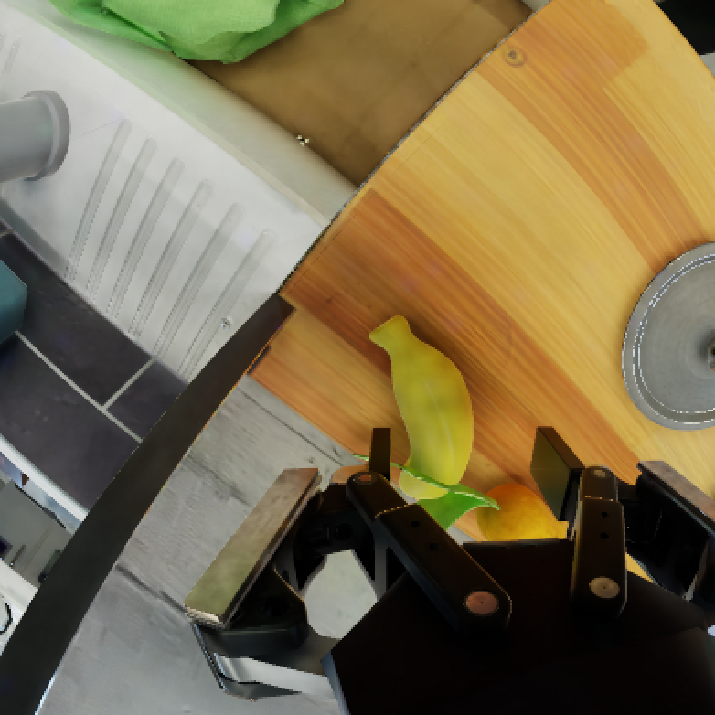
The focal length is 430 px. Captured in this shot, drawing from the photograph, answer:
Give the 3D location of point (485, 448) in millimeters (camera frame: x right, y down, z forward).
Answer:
(64, 46, 206)

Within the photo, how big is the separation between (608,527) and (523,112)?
13.8 cm

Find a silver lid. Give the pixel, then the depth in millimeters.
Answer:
[710, 333], 145 millimeters

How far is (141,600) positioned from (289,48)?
0.918 ft

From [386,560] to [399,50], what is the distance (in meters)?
0.24

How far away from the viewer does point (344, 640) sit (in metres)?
0.07

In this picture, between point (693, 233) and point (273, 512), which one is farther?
point (693, 233)

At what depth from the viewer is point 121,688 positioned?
0.289 feet

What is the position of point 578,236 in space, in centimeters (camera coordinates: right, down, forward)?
(8.5, -4.9, 14.7)

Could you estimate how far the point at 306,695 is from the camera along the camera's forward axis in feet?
0.40

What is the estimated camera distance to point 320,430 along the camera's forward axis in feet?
0.73

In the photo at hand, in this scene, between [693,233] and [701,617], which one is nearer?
[701,617]

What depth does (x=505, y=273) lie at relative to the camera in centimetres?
16.2

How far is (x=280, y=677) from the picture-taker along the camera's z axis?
0.223 feet

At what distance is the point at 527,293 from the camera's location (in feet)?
0.54

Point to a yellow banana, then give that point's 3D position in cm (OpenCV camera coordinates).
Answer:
(425,416), at (2.7, 2.3, 16.6)

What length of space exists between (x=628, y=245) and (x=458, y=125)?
8.1 centimetres

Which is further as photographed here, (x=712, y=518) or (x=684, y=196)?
(x=684, y=196)

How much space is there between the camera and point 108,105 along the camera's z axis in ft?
0.51
